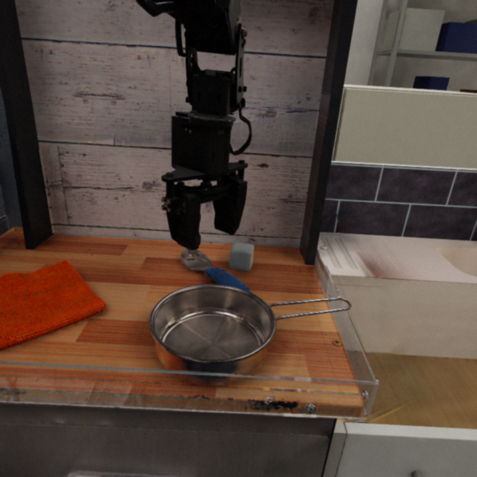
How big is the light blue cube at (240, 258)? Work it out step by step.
Physical size ≈ 3.2 cm
Opposite edges: (239, 270), (243, 243)
Apparent size = sqrt((243 - 239)^2 + (270 - 243)^2) = 27 px
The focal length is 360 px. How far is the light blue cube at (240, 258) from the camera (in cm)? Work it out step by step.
Distance = focal length * physical size / apparent size = 360 * 3.2 / 27 = 42.7 cm
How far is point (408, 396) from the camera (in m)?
0.36
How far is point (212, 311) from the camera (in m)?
0.34
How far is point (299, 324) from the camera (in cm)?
33.2
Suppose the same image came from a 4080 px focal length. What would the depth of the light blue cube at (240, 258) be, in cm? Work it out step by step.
Distance = focal length * physical size / apparent size = 4080 * 3.2 / 27 = 483.6 cm
